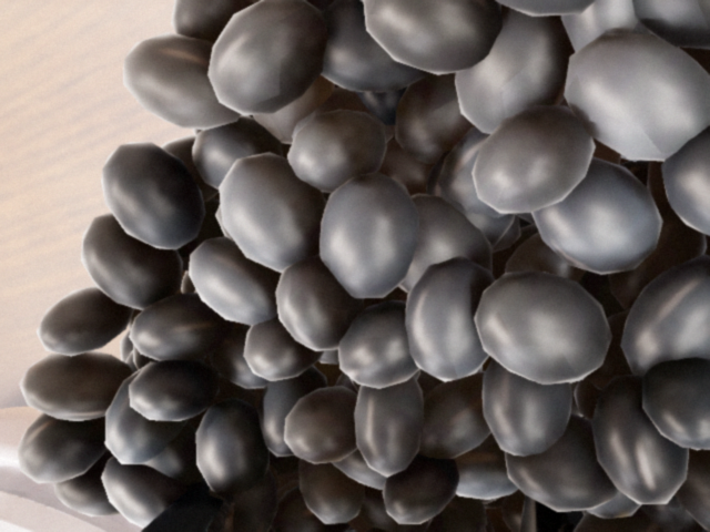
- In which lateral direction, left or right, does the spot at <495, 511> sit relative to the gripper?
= right
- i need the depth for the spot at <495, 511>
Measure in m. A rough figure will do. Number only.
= 0.11
